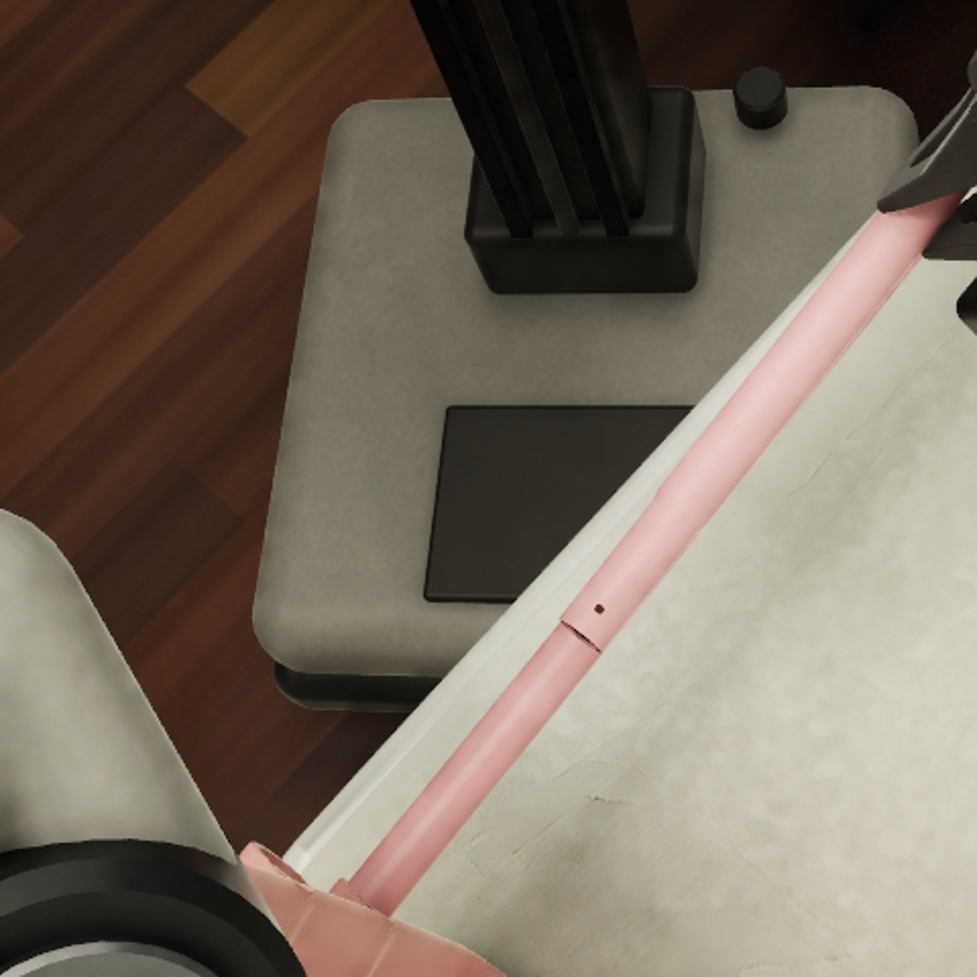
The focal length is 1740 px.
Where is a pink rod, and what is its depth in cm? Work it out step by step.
Position in the image: (601, 619)
Opposite edges: (741, 386), (787, 423)
Size in pixels = √((787 - 741)² + (423 - 386)²) = 59 px
True size ≈ 1.6 cm
Depth = focal length · true size / size in pixels = 1740 · 1.6 / 59 = 47.2 cm
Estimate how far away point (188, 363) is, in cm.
154.6
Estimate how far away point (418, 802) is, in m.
0.531
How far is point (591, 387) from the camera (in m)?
1.262
